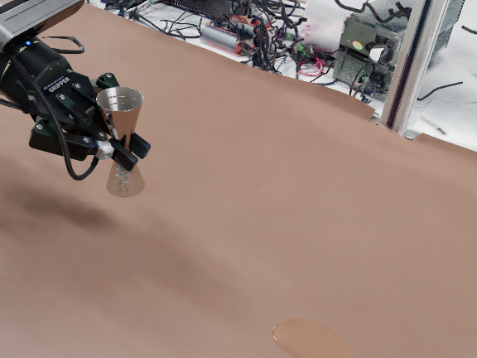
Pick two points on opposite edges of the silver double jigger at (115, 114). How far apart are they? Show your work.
Physical size ≈ 5.3 cm
Edges: (111, 135), (122, 86)
Size in the image = sqrt((122 - 111)^2 + (135 - 86)^2) = 50 px
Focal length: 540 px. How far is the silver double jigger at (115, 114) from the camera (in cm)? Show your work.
Depth = focal length * physical size / size in the image = 540 * 5.3 / 50 = 57.2 cm
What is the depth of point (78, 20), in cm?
109.1
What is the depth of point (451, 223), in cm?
71.6
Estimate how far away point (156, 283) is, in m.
0.610
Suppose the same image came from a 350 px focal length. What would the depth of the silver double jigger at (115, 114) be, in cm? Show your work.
Depth = focal length * physical size / size in the image = 350 * 5.3 / 50 = 37.1 cm
